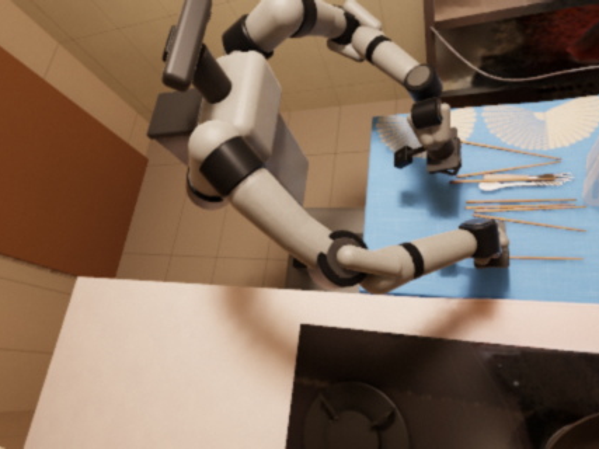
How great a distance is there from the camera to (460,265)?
0.967 m

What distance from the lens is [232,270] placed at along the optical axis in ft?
6.716

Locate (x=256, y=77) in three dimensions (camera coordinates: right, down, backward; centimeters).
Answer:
(-8.1, -27.0, -72.1)

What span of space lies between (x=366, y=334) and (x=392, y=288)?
0.334 m

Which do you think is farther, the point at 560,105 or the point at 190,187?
the point at 560,105

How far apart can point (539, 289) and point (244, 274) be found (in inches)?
54.63

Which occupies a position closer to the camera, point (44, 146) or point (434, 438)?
point (434, 438)

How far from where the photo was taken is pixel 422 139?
84.4 cm

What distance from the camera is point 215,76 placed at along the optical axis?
66.8 cm

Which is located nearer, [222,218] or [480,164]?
[480,164]

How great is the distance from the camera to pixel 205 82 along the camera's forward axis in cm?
66.5

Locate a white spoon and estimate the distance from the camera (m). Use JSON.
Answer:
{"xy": [554, 183], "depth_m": 0.960}

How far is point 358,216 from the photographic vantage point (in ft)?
5.606

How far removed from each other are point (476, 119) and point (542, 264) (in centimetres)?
41.9

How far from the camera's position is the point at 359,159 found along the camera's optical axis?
80.21 inches

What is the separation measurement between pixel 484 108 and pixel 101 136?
6.451 ft

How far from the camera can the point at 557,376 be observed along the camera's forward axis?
78.5 cm

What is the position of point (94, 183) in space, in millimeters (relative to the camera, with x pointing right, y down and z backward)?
(-1141, -231, -2140)
